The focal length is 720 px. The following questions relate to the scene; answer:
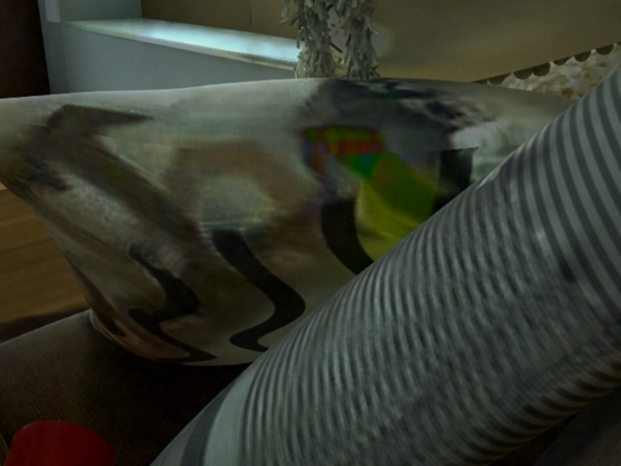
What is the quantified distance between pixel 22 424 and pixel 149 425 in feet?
0.364

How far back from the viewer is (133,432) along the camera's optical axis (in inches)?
23.68

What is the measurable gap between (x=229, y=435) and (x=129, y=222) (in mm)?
140

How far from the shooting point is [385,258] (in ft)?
1.298

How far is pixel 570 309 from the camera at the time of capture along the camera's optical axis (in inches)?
10.29

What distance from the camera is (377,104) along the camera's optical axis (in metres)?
0.462

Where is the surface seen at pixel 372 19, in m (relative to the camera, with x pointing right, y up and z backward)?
(0.037, 0.126, -0.426)

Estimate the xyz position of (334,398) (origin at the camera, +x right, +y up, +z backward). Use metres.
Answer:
(0.011, -0.077, -0.329)

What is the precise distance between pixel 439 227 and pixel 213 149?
146 millimetres

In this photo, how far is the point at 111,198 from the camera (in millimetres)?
414

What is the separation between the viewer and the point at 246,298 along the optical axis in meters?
0.462

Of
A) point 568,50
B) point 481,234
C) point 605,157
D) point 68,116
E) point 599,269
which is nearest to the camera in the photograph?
point 599,269

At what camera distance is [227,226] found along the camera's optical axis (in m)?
0.429

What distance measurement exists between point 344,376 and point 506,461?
28.6 centimetres

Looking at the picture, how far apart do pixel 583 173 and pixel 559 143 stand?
0.035m

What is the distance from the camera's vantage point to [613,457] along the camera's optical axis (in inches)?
9.55

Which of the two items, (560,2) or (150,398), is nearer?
(560,2)

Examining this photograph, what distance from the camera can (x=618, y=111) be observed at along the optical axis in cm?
29.1

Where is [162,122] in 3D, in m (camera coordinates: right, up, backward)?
(-0.087, 0.065, -0.424)

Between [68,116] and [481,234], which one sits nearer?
[481,234]

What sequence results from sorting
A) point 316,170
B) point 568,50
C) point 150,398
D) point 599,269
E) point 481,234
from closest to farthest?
point 599,269 < point 481,234 < point 316,170 < point 568,50 < point 150,398

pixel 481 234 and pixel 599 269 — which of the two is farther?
pixel 481 234

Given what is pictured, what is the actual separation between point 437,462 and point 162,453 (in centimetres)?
20.6
